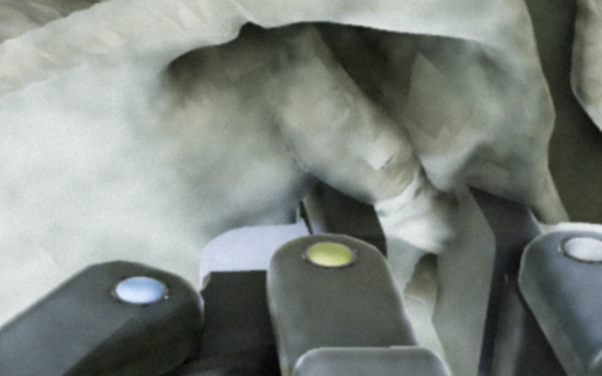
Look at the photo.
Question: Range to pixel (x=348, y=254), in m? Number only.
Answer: 0.128

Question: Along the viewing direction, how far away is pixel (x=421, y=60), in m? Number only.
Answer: 0.146

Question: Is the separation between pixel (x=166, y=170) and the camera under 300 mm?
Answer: Yes.

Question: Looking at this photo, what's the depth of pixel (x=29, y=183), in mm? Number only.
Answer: 140

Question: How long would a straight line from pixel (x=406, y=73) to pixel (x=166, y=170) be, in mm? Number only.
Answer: 28

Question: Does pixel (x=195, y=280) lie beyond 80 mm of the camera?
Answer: Yes.

